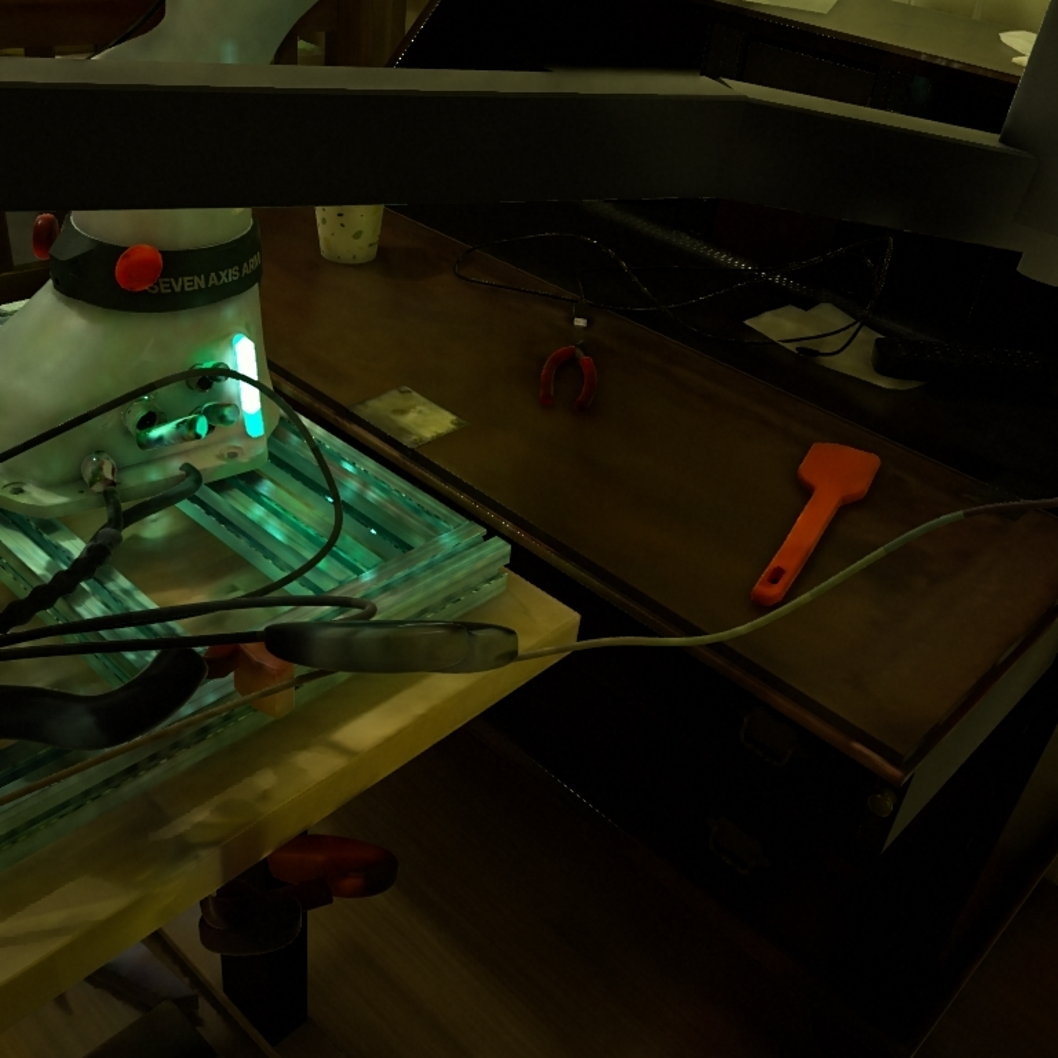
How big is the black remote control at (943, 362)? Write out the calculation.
Actual size ≈ 16.4 cm
Edges: (870, 356), (1049, 373)
Size in pixels = √((1049 − 870)² + (373 − 356)²) = 180 px
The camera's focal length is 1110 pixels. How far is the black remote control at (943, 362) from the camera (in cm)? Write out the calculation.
Distance = focal length × actual size / size in pixels = 1110 × 16.4 / 180 = 101.1 cm
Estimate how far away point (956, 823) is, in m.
1.038
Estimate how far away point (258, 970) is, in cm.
116.8
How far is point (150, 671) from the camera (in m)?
0.529
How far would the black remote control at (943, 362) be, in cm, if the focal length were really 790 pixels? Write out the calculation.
Distance = focal length × actual size / size in pixels = 790 × 16.4 / 180 = 72.0 cm
